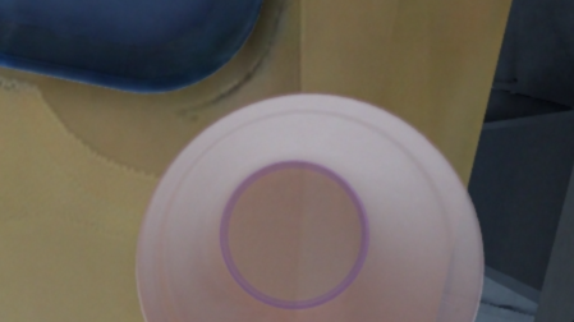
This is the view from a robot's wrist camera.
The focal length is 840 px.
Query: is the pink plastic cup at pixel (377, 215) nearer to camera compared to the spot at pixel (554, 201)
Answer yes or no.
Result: yes
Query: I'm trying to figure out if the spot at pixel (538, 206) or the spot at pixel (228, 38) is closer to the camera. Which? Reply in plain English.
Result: Closer: the spot at pixel (228, 38)
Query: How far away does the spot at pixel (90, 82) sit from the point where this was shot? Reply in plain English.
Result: About 9 inches.
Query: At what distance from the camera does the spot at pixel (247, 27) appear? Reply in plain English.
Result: Its depth is about 9 inches.
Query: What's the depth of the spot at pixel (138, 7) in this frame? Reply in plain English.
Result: It's 10 inches away.
